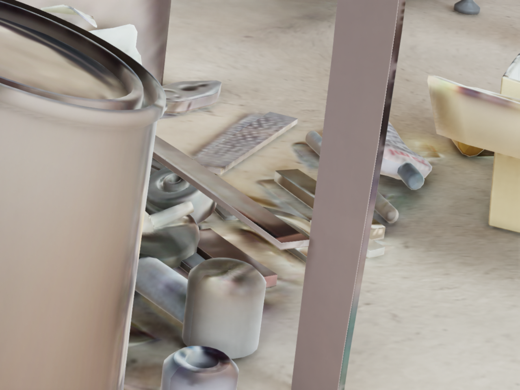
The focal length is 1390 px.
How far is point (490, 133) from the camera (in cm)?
79.9
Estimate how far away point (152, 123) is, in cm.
63.6
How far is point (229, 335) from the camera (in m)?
0.771
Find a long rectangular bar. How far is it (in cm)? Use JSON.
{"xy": [289, 176], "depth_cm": 103.8}
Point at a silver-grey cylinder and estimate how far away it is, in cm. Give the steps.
Position in the image: (216, 321)
Opposite edges: (185, 302), (262, 312)
Size in pixels = √((262 − 185)² + (312 − 302)²) = 78 px
Actual size ≈ 4.3 cm
Depth = focal length × actual size / size in pixels = 1390 × 4.3 / 78 = 76.6 cm
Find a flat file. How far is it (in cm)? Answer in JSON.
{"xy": [224, 152], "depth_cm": 108.2}
